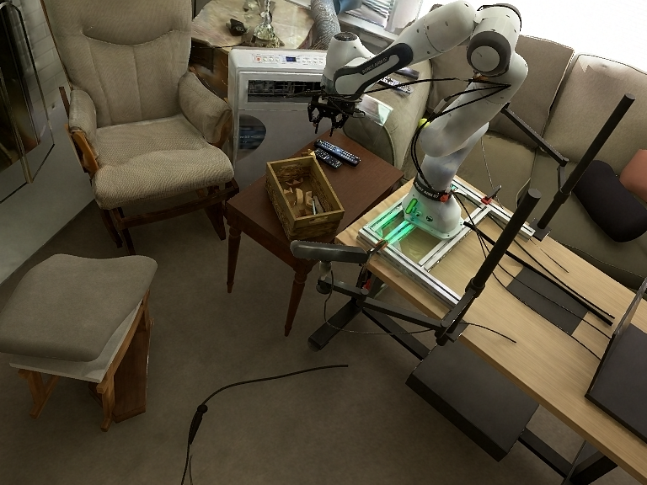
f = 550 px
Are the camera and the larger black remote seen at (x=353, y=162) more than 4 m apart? Nope
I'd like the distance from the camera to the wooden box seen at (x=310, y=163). The wooden box seen at (x=310, y=163) has a depth from the camera of 2.1 m.
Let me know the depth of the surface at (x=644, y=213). The depth of the surface at (x=644, y=213) is 2.4 m.
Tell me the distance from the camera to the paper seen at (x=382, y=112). The distance between the lens and the paper seen at (x=382, y=112) is 2.4 m.
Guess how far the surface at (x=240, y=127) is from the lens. From where the picture was taken, the surface at (x=240, y=127) is about 2.3 m away.
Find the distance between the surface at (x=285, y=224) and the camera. The distance between the camera and the surface at (x=285, y=224) comes out to 2.0 m.
